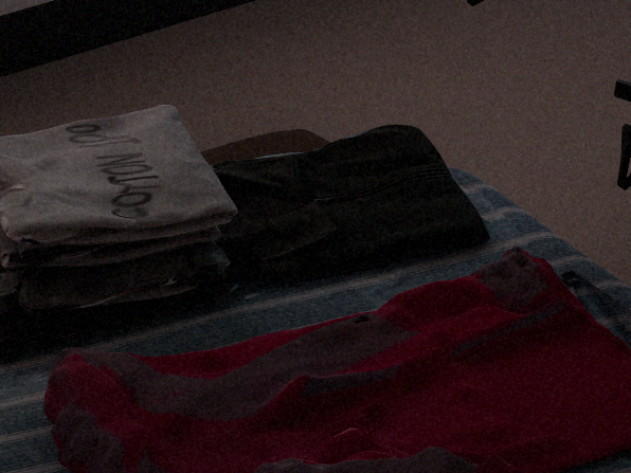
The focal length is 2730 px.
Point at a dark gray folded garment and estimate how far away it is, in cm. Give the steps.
Position in the image: (68, 291)
Opposite edges: (15, 299), (228, 259)
Span in the image = sqrt((228 - 15)**2 + (299 - 259)**2) = 217 px
Physical span ~ 26.5 cm
Depth = focal length * physical span / span in the image = 2730 * 26.5 / 217 = 333.4 cm
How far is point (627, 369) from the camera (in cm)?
312.7
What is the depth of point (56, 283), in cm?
327.9
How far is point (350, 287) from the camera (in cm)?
337.0
